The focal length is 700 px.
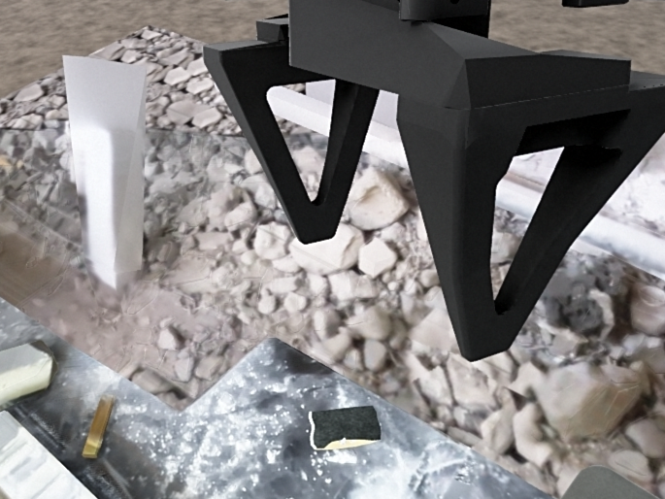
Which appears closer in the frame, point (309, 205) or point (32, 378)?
point (309, 205)

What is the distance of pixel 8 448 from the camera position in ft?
1.282

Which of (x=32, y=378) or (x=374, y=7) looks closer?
(x=374, y=7)

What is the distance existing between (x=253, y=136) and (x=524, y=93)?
11.9 centimetres

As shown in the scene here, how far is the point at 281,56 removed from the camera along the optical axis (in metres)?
0.233

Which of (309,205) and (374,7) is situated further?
(309,205)

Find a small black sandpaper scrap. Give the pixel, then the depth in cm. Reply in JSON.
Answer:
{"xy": [326, 432], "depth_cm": 42.8}

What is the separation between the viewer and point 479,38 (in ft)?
0.451

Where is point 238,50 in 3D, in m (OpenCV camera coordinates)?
(-0.031, -0.065, 0.224)

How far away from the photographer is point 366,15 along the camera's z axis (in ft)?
0.504

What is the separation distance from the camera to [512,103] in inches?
5.31

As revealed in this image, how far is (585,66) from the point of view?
142 mm

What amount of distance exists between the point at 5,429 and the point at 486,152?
36.3cm

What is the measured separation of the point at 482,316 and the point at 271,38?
120mm

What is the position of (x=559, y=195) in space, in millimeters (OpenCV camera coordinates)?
(56, -13, 176)

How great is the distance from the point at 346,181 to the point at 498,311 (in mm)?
95

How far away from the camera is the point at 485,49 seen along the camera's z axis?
133 millimetres

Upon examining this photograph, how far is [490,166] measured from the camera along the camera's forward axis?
142mm
